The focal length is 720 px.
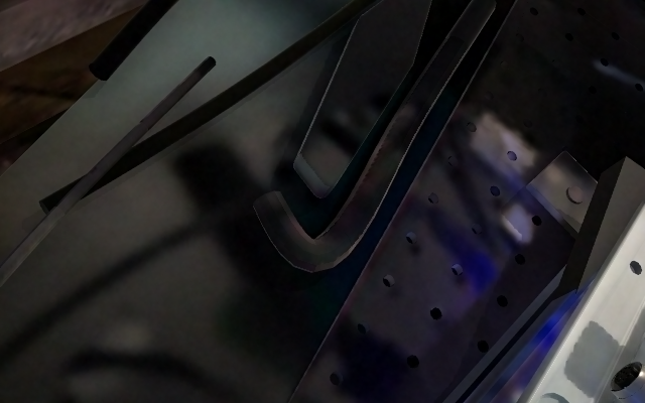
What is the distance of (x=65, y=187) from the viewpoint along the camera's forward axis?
0.281 meters

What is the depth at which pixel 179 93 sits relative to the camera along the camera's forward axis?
0.306m

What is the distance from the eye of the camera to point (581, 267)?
28.8cm

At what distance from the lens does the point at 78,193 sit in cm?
27.1

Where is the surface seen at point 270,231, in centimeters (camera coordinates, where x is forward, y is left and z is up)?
(30.1, 2.2, -1.2)

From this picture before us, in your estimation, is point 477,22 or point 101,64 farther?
point 477,22

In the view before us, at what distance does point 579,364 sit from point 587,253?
0.174ft

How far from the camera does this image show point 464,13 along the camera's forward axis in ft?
1.283

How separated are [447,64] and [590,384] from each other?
17.7 cm

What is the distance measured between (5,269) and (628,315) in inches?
9.01

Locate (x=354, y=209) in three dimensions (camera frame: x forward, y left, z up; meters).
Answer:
(0.312, -0.014, -0.003)

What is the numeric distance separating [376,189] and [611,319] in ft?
0.359

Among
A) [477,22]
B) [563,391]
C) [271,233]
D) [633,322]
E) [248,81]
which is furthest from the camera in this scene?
[477,22]

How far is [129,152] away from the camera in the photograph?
0.295 meters

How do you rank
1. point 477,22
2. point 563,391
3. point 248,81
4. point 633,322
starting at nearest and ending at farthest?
point 563,391 → point 633,322 → point 248,81 → point 477,22

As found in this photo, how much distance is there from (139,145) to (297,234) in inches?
2.96

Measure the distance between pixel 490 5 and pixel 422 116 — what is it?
9.3cm

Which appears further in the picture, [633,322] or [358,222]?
[358,222]

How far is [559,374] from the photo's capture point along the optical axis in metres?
0.252

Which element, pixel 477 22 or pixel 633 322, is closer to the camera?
pixel 633 322

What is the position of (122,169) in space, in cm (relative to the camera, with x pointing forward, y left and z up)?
(29.2, 8.1, 1.3)

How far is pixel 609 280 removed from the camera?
0.912 ft

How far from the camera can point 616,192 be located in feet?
1.005
